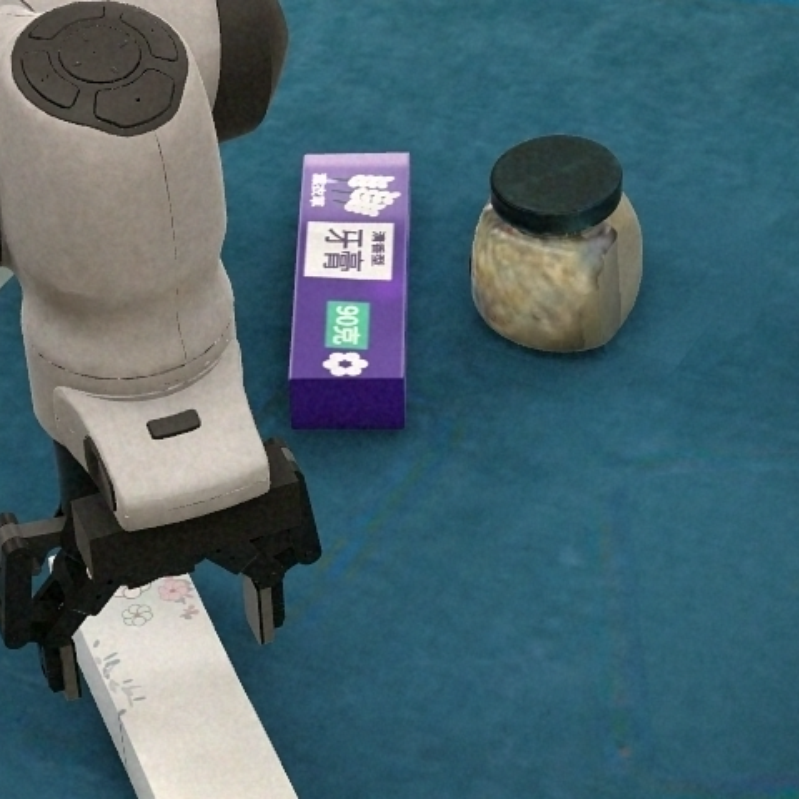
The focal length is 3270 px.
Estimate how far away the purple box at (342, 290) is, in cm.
170.7
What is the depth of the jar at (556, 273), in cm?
179.8
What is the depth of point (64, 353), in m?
1.318
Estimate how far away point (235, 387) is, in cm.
133.1
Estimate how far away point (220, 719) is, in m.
1.479
